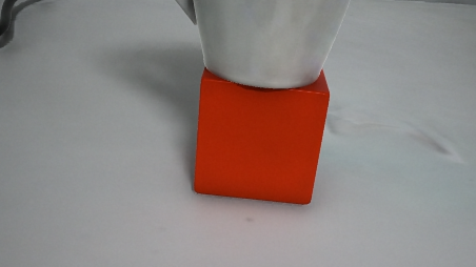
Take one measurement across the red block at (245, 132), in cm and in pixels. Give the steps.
True span ≈ 4.9 cm
Opposite edges: (198, 129), (322, 137)
Span in the image = sqrt((322 - 198)^2 + (137 - 129)^2) = 124 px
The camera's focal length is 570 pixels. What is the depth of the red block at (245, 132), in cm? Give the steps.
Distance from the camera = focal length * true span / span in the image = 570 * 4.9 / 124 = 22.5 cm
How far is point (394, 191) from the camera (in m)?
0.266
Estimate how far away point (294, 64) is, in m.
0.209
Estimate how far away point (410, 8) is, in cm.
71.0
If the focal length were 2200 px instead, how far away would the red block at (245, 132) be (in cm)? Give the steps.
Distance from the camera = focal length * true span / span in the image = 2200 * 4.9 / 124 = 86.9 cm
